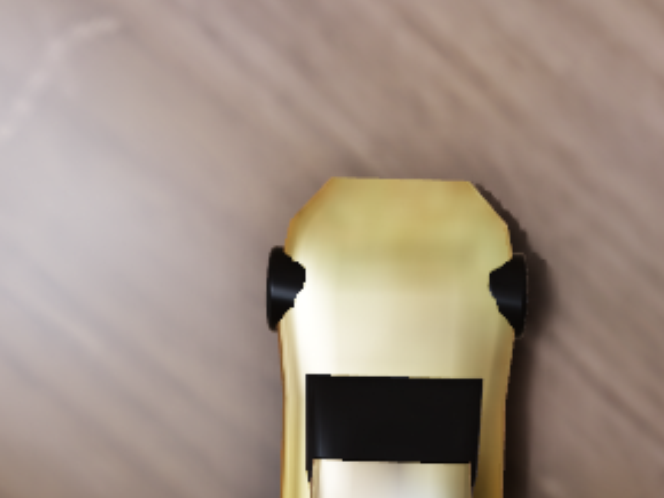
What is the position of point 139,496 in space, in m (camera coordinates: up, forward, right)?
(-0.030, 0.173, -0.023)

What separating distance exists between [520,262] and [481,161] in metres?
0.015

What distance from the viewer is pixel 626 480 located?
170mm

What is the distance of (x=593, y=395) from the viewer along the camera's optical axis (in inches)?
6.69

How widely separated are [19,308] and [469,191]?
0.055 meters

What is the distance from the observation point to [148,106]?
0.561 ft

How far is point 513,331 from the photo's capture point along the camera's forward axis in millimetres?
162

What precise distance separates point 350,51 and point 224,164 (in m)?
0.020

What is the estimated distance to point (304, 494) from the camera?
0.531ft

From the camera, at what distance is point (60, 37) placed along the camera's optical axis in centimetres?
17.1

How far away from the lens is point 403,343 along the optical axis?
0.526ft

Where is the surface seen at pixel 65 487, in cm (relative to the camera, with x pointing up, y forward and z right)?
(-2.9, 17.4, -3.2)

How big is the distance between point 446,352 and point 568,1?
0.044 m

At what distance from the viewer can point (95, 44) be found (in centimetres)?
17.1
